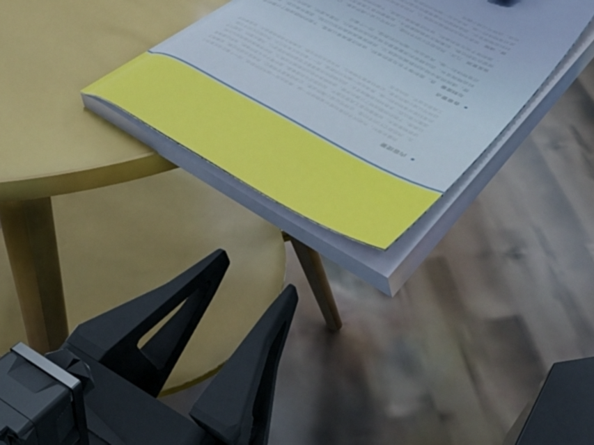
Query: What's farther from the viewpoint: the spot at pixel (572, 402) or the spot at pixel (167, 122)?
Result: the spot at pixel (572, 402)
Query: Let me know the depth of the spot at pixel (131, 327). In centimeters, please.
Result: 26.1 centimeters
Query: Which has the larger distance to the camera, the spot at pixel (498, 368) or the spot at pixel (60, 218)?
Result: the spot at pixel (498, 368)
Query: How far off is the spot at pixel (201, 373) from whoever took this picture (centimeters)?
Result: 72.1 centimeters
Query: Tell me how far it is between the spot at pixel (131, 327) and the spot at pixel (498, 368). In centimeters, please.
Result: 91.1 centimeters
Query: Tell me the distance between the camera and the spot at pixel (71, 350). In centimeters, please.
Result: 25.3 centimeters
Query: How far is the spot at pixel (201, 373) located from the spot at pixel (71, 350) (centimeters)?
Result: 48.3 centimeters
